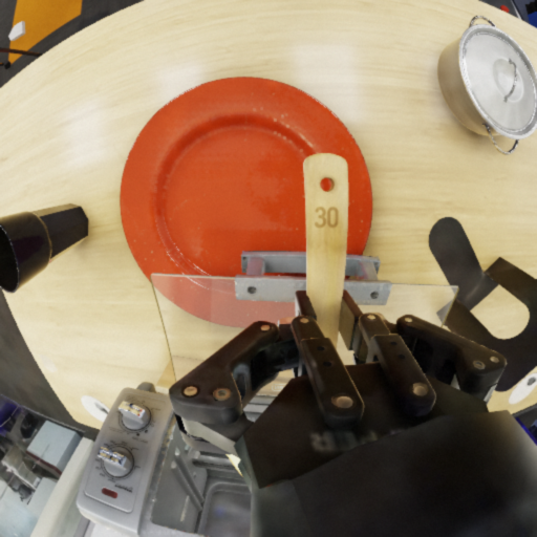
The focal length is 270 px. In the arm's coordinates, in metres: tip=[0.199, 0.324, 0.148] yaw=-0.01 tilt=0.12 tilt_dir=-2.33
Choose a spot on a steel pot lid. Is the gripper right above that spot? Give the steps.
Steel pot lid: pixel (507, 77)
Spot straight below the gripper: (311, 259)
Gap right in the picture ≈ 0.197 m
Gap up in the picture ≈ 0.204 m
Picture right, in the arm's axes = (cos(yaw), sin(yaw)) = (cos(-0.01), sin(-0.01)) = (1.000, -0.010)
Picture up, in the arm's axes = (-sin(yaw), cos(yaw)) = (0.010, 1.000)
Move = gap right * picture right + gap up * picture up = 0.197 * (1.000, -0.010) + 0.204 * (0.010, 1.000) = (0.199, 0.202) m
New position = tip + move = (0.199, 0.324) + (0.199, 0.202) = (0.398, 0.526) m
Length of the move = sqrt(0.199^2 + 0.202^2) = 0.284 m
Lined up (within 0.02 m)? 0.284 >= 0.02, so no
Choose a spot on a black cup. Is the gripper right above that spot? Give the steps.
Black cup: pixel (52, 231)
Spot straight below the gripper: (311, 259)
Gap right in the picture ≈ -0.268 m
Gap up in the picture ≈ 0.041 m
Picture right, in the arm's axes = (cos(yaw), sin(yaw)) = (cos(-0.01), sin(-0.01)) = (1.000, -0.010)
Picture up, in the arm's axes = (-sin(yaw), cos(yaw)) = (0.010, 1.000)
Move = gap right * picture right + gap up * picture up = -0.268 * (1.000, -0.010) + 0.041 * (0.010, 1.000) = (-0.268, 0.044) m
New position = tip + move = (0.199, 0.324) + (-0.268, 0.044) = (-0.069, 0.368) m
Length of the move = sqrt((-0.268)^2 + 0.044^2) = 0.272 m
Lined up (within 0.02 m)? 0.272 >= 0.02, so no
